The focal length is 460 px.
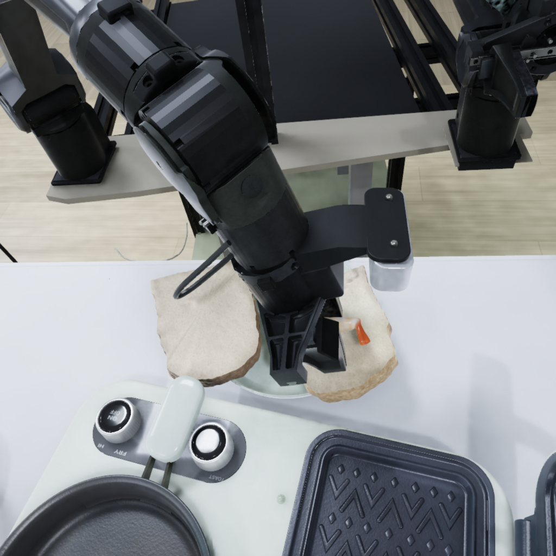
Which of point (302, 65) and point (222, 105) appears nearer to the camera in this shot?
point (222, 105)

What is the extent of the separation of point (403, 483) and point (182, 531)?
0.548 feet

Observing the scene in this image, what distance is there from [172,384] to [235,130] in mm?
209

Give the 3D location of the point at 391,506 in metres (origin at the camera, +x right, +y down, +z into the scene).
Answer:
(0.082, 0.165, 0.335)

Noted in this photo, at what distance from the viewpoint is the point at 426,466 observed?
34.4cm

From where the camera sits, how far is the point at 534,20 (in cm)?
40.8

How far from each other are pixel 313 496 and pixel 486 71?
15.69 inches

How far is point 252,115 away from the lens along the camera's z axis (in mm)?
244

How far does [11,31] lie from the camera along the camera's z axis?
465mm

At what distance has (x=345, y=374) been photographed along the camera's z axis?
1.341 feet

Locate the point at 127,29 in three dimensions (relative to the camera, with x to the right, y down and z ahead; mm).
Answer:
(-82, -136, 253)

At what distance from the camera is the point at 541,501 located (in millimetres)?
296

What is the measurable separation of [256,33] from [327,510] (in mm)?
536

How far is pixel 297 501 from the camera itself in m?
0.34

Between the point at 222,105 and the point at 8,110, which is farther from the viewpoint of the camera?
the point at 8,110

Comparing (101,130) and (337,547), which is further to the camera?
(101,130)

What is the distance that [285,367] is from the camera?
0.31 metres

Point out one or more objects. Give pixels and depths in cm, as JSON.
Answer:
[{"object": "shrimp", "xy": [346, 321], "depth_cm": 41.8}]
